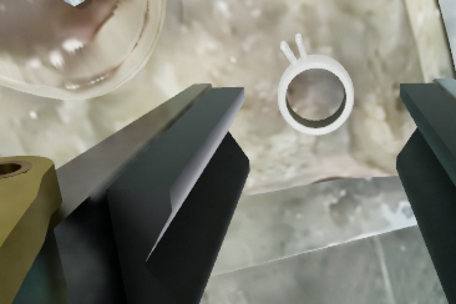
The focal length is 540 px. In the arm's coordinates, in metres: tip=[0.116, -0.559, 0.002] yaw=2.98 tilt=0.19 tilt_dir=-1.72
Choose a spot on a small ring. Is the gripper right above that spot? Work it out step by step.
Small ring: at (313, 126)
Going straight down, the gripper lands at: (323, 120)
Error right in the image ≈ -0.004 m
Error up in the image ≈ -0.002 m
Image right, in the arm's axes = (cos(yaw), sin(yaw)) = (cos(2.98), sin(2.98)) = (-0.987, 0.161)
Image up, in the arm's axes = (-sin(yaw), cos(yaw)) = (-0.161, -0.987)
Move = error right · image right + error up · image up = -0.004 · (-0.987, 0.161) + (-0.002) · (-0.161, -0.987) = (0.004, 0.001) m
Target = tip + move = (0.116, -0.559) + (0.004, 0.001) = (0.120, -0.558) m
Length of the move = √(0.004² + 0.001²) = 0.004 m
Lined up (within 0.02 m)? 0.004 < 0.02, so yes
